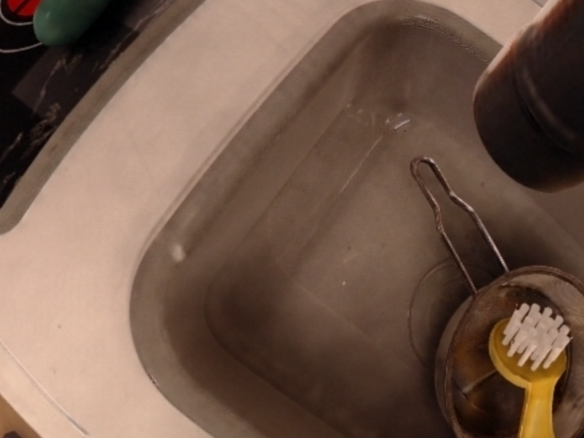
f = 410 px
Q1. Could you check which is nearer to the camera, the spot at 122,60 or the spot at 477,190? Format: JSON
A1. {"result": "spot at 122,60"}

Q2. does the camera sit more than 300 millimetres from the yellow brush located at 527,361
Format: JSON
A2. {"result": false}

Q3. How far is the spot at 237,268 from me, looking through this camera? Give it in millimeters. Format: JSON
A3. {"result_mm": 191}

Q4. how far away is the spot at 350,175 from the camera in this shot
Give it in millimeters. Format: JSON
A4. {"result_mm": 203}

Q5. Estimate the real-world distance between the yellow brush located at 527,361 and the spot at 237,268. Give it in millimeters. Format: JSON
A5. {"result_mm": 144}

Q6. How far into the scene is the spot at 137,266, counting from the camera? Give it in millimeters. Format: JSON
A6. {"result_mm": 128}

